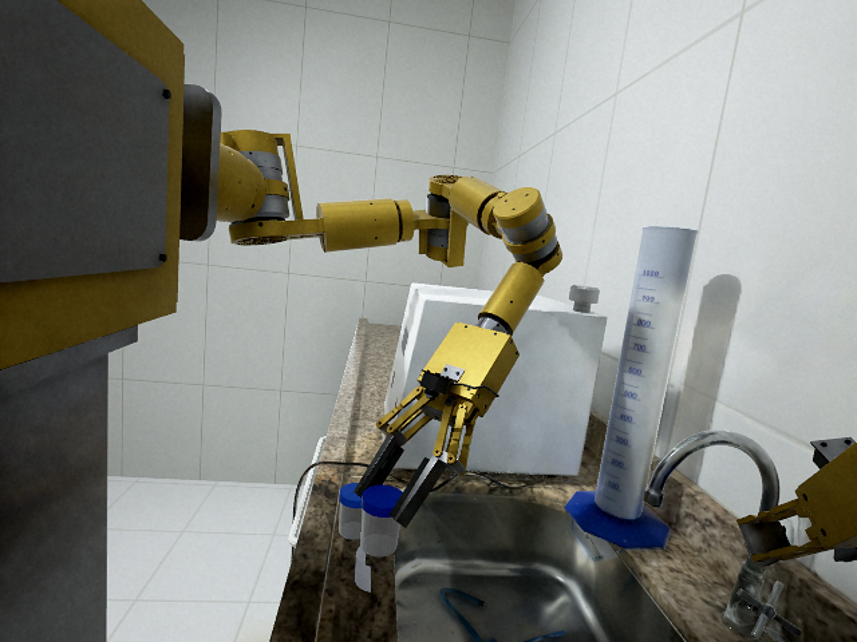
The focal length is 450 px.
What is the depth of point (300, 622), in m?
0.421
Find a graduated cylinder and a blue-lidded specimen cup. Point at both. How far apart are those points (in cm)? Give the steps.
Graduated cylinder: pixel (636, 384), depth ≈ 63.6 cm
Blue-lidded specimen cup: pixel (384, 534), depth ≈ 45.5 cm
Offset across the image ≈ 36.2 cm
Depth offset = 63.6 - 45.5 = 18.1 cm
Distance = √(offset across the image² + depth offset²) = √(36.2² + 18.1²) = 40.5 cm
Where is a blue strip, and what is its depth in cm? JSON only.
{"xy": [473, 599], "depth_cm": 70.7}
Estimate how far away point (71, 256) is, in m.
0.282
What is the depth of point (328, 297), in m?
2.179
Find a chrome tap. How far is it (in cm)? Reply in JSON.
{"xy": [652, 495], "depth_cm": 46.9}
